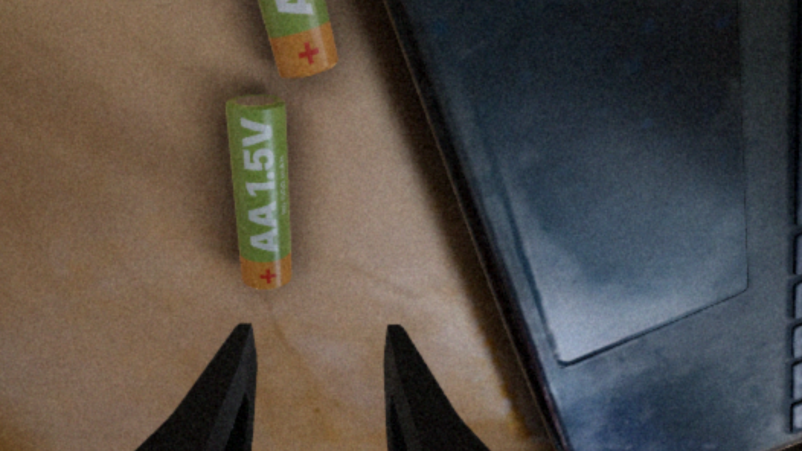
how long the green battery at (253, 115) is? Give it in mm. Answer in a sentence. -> Based on the photo, the length of the green battery at (253, 115) is estimated at 51 mm.
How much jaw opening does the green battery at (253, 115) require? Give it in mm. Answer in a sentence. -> The real-world width of the green battery at (253, 115) is close to 14 mm.
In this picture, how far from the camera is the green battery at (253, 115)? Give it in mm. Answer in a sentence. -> Seen from the camera, the green battery at (253, 115) lies at a depth of 121 mm.
